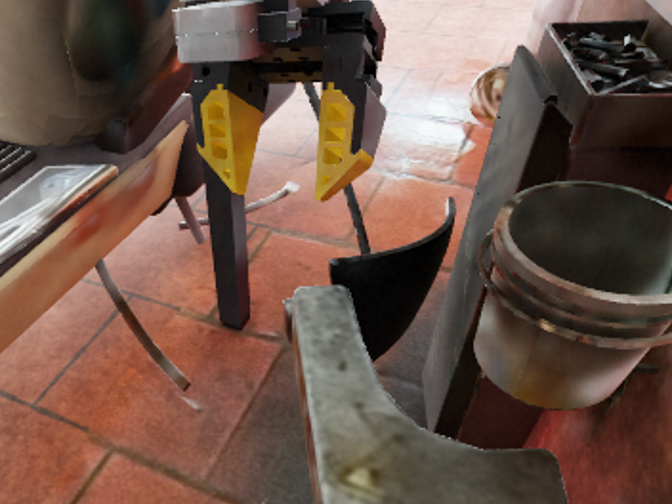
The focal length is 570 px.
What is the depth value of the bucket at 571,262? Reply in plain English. Around 480 millimeters.
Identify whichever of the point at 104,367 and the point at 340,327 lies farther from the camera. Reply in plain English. That would be the point at 104,367.
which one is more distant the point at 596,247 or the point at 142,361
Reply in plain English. I think the point at 142,361.
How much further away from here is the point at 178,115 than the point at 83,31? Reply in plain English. The point at 178,115 is farther by 229 millimeters.
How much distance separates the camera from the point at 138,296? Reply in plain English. Close to 1038 millimeters.
